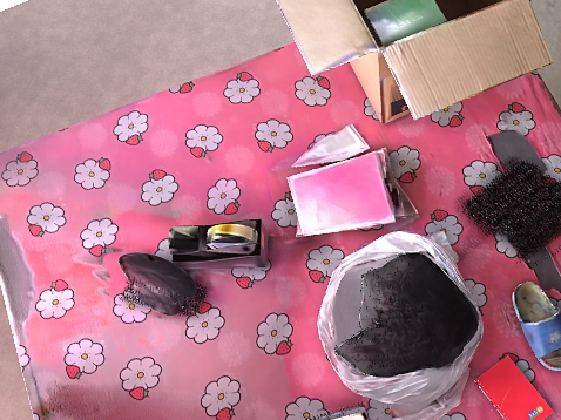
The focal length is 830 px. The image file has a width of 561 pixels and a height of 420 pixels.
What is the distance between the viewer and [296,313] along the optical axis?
164.1cm

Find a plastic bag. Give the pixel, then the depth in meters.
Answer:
(431,391), 1.489 meters

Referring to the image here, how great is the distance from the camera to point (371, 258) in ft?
5.239

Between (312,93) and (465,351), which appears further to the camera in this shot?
(312,93)

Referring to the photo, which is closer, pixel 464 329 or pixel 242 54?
pixel 464 329

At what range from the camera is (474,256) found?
64.59 inches

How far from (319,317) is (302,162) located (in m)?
0.356

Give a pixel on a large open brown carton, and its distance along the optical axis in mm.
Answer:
[505,19], 1496 mm

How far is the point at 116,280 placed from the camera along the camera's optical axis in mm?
1711

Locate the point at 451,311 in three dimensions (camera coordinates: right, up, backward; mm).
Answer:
(317, -189, -1530)

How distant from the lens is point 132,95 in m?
2.853

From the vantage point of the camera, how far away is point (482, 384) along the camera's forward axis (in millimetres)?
1542

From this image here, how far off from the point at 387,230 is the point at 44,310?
2.369ft

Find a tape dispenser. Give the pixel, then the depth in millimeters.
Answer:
[214, 241], 1621 millimeters

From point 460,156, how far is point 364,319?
1.400ft

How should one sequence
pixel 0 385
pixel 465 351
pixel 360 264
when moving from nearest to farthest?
pixel 465 351 < pixel 360 264 < pixel 0 385

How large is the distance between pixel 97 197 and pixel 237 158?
31.1 cm

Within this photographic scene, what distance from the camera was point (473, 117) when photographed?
1.753m

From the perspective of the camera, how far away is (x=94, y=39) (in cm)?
295.8

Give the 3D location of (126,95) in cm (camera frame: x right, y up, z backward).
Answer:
(-53.1, 39.4, -285.5)
